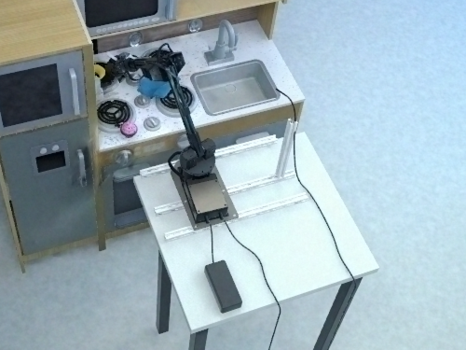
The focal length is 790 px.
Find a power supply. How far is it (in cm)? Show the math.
Position in the image: (214, 275)
Edge pixels: (213, 263), (232, 309)
Size in the image = √((232 - 213)² + (309 - 263)²) = 50 px
Actual size ≈ 13.0 cm
Depth = focal length × actual size / size in the image = 790 × 13.0 / 50 = 205.4 cm
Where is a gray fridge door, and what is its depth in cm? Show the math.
Position in the image: (57, 168)
Edge pixels: (10, 196), (93, 177)
Size in the image = √((93 - 10)² + (196 - 177)²) = 85 px
Actual size ≈ 25.5 cm
Depth = focal length × actual size / size in the image = 790 × 25.5 / 85 = 237.0 cm
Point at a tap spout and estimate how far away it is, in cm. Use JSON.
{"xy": [223, 23], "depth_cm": 249.0}
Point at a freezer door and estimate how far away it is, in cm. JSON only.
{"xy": [22, 102], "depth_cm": 208.3}
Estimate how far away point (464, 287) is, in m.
2.880
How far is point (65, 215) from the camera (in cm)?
257.1
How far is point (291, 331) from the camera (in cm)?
271.1
